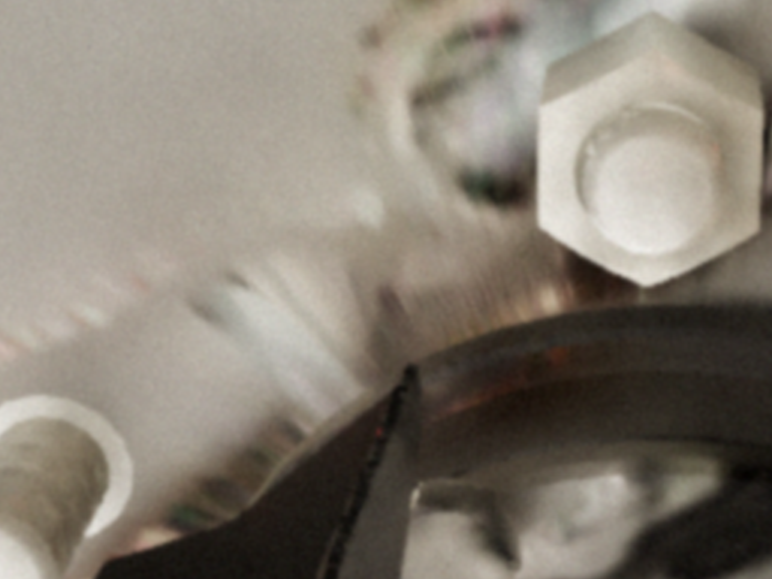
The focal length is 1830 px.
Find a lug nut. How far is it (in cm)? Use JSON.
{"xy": [607, 76], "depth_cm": 15.7}
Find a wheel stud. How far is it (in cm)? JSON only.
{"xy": [16, 550], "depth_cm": 16.7}
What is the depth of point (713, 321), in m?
0.18
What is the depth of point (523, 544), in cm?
16.2
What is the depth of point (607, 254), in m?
0.16
